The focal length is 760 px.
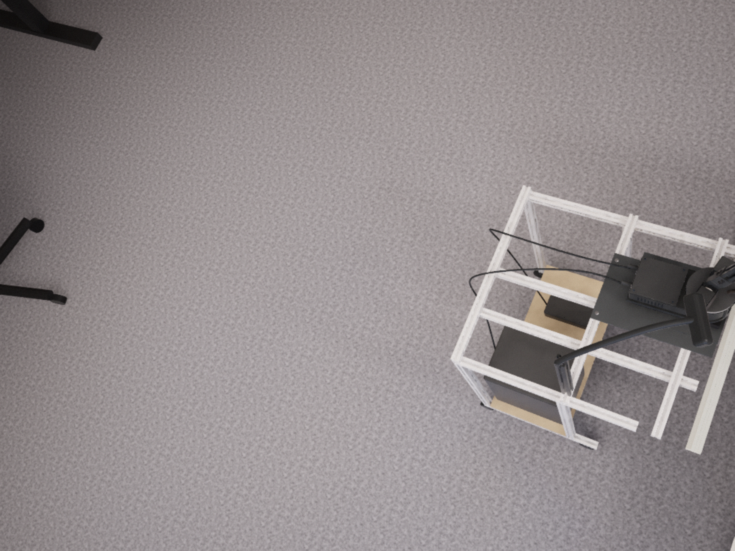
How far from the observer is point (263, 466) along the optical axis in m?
2.397

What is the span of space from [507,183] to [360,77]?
0.728m

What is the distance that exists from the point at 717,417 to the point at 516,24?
4.916 ft

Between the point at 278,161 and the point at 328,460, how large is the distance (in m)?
1.113

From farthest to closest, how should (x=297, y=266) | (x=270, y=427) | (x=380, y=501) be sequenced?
1. (x=297, y=266)
2. (x=270, y=427)
3. (x=380, y=501)

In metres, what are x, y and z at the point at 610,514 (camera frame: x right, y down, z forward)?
(0.662, 0.651, 2.065)

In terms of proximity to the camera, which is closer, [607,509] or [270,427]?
[607,509]

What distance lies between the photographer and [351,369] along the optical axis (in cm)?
242.8

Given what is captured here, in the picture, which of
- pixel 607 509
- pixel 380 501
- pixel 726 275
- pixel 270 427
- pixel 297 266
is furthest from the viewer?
pixel 297 266

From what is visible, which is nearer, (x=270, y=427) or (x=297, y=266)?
(x=270, y=427)

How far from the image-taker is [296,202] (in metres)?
2.714

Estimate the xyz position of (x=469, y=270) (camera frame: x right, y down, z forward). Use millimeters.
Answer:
(326, -15, 2433)

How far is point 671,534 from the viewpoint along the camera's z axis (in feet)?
6.581

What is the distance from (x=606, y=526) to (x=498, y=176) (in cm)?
113.3

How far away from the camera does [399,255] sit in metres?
2.522

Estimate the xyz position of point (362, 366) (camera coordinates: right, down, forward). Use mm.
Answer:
(-17, 292, 2421)

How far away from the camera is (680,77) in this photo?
2460 mm

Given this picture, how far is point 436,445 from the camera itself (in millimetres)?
2265

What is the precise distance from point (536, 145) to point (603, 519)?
119.2cm

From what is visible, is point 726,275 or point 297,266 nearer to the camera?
point 726,275

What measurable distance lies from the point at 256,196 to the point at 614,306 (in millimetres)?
1504

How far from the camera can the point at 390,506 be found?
88.20 inches

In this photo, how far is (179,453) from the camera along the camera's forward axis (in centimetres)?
249.6
